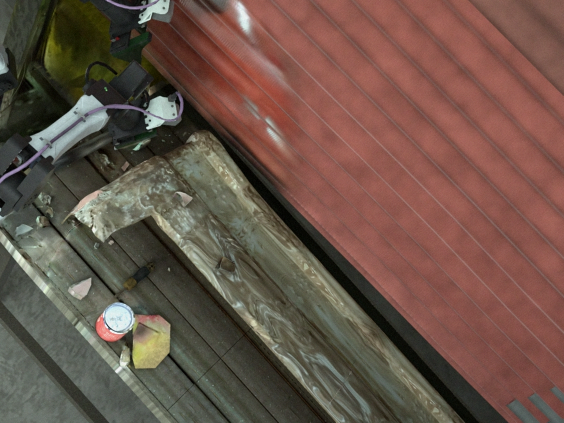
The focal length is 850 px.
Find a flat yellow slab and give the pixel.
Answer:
(146, 330)

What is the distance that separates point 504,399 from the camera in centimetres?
211.3

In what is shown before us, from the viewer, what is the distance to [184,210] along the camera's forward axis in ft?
6.13

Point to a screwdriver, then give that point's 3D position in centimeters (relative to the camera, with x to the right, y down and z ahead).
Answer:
(148, 269), at (-31.1, 13.6, 198.7)

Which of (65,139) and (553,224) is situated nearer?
(65,139)

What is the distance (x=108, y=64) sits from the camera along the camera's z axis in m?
2.39

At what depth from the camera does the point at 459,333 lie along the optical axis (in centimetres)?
204.2

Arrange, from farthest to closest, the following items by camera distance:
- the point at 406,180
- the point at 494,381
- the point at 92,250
the point at 494,381 > the point at 92,250 > the point at 406,180

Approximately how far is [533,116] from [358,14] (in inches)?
15.02

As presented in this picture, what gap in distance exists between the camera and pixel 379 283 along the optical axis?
2.11 m

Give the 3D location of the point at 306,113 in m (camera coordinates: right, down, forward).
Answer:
(0.053, -0.215, 1.879)

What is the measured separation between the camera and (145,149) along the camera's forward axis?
2.15m

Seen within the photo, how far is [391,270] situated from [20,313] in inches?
44.36

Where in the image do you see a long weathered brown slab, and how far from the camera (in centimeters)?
[311,327], 189.7 centimeters

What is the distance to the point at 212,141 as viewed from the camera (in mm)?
1997

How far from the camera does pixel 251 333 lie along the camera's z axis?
2.07m

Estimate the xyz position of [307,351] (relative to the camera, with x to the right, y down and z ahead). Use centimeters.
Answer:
(5.5, 30.6, 186.1)

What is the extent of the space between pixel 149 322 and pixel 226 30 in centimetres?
68.1

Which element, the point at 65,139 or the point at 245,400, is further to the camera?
the point at 245,400

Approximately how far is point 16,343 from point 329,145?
1.16m
